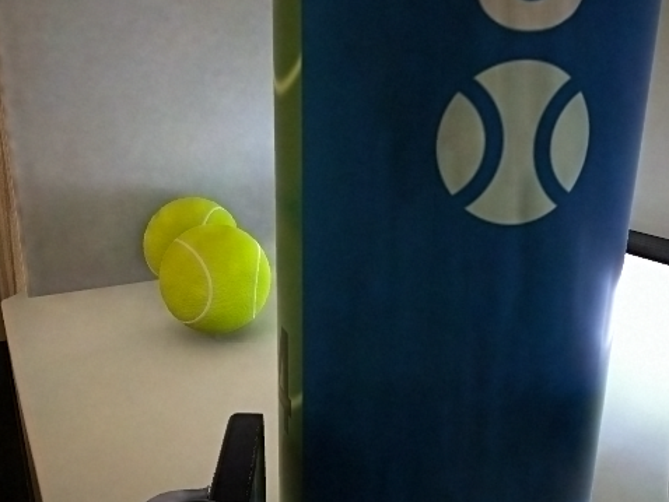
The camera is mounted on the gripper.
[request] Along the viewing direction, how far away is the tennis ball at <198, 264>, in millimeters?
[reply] Roughly 395 millimetres
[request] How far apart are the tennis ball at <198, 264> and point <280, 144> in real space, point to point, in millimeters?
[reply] Roughly 264 millimetres
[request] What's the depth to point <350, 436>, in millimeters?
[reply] Roughly 138 millimetres
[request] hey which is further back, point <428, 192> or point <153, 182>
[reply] Point <153, 182>
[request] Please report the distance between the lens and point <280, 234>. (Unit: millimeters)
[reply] Roughly 147 millimetres
